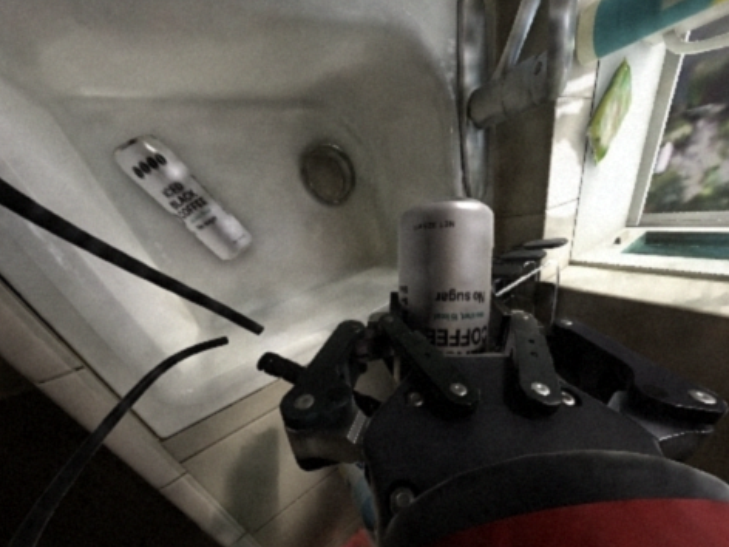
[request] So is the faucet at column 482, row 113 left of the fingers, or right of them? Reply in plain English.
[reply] Right, I think.
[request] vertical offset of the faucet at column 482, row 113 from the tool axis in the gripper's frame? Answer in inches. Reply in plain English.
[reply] In the gripper's own frame, the vertical correction needed to align with the faucet at column 482, row 113 is 6.7 in up.
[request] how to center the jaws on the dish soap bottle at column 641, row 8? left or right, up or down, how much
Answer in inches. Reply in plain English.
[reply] The move is 9.5 in to the right and 10.1 in up.
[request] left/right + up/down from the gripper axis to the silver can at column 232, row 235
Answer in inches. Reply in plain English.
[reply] To line the gripper up with the silver can at column 232, row 235 in its own frame, it should move 10.4 in to the left and 0.7 in up.
